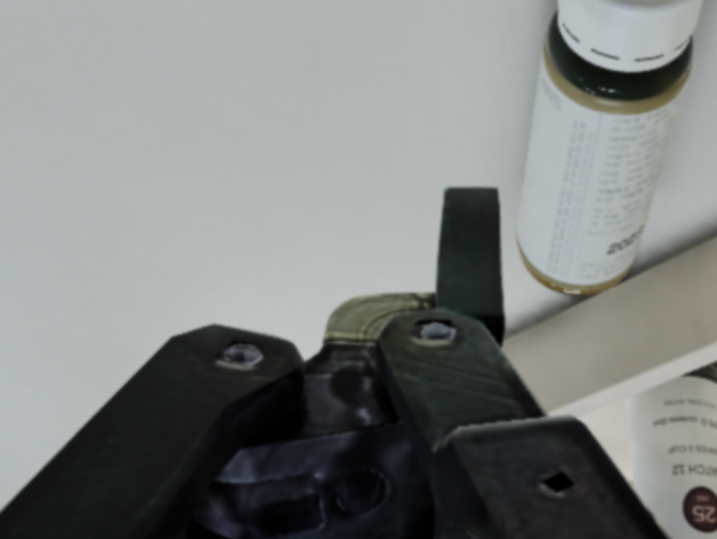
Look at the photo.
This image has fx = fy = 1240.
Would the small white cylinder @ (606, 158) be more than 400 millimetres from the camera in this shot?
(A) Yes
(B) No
(B) No
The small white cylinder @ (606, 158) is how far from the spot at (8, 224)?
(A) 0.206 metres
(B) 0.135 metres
(B) 0.135 metres
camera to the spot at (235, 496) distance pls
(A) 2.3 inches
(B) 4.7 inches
(B) 4.7 inches
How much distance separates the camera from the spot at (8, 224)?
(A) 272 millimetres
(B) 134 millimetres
(A) 272 millimetres
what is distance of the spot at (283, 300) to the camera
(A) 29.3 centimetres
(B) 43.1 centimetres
(A) 29.3 centimetres
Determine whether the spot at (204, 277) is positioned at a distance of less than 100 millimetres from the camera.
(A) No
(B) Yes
(A) No
